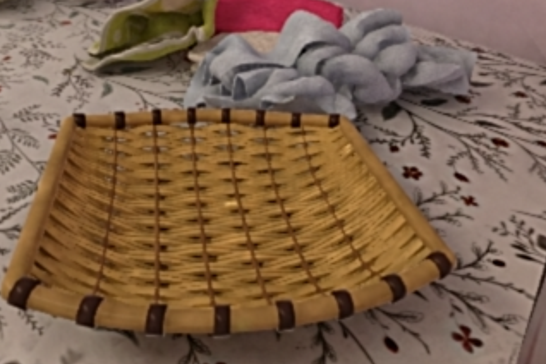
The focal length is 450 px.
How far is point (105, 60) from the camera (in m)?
0.43
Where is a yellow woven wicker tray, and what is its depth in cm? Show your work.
Position in the image: (52, 270)
Edge pixels: (27, 217), (432, 227)
Span in pixels = √((432 - 27)² + (227 - 217)²) = 405 px
True span ≈ 20.2 cm
Depth = focal length · true span / span in pixels = 450 · 20.2 / 405 = 22.4 cm
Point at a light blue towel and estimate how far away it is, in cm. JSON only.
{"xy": [361, 60], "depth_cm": 37.3}
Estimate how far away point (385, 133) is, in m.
0.40
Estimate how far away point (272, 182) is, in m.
0.31
